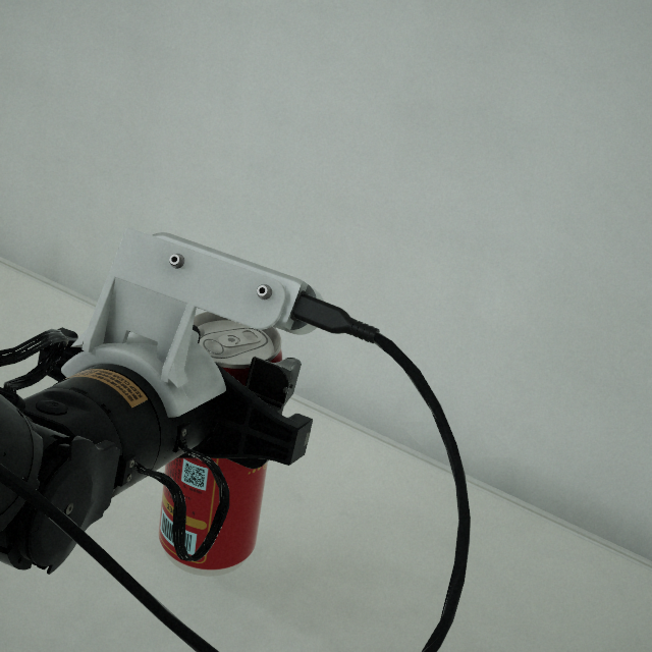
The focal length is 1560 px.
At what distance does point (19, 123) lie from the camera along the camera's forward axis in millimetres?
1143

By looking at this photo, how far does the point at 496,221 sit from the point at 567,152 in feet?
0.228

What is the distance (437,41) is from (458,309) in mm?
176

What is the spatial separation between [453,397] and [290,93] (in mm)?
227

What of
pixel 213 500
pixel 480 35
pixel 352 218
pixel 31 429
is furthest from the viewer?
pixel 352 218

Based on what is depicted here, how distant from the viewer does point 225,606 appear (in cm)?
92.3

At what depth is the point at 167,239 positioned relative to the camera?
0.719m

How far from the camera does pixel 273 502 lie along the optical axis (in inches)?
39.77

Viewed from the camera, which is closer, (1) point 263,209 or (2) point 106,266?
(1) point 263,209

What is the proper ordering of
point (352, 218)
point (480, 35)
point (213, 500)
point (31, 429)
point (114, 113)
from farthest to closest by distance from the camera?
point (114, 113) > point (352, 218) > point (480, 35) > point (213, 500) > point (31, 429)

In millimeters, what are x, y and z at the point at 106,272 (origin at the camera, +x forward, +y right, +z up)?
(1159, -163, 40)

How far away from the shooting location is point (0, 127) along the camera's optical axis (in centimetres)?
115.6

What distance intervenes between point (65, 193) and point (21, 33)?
0.120 meters

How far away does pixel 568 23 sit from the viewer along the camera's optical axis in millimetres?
883

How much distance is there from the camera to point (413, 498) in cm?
103.3

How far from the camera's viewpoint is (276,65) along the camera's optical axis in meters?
1.001

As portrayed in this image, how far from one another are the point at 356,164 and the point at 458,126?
3.24 inches

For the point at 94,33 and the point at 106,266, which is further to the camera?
the point at 106,266

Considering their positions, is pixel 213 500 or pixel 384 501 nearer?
pixel 213 500

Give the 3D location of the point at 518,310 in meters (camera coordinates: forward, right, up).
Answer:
(0.980, 0.121, 0.010)

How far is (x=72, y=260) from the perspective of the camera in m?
1.173

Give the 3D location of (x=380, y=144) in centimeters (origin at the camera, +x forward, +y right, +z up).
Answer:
(98.4, 3.4, 11.5)

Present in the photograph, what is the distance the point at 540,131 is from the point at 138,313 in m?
0.313
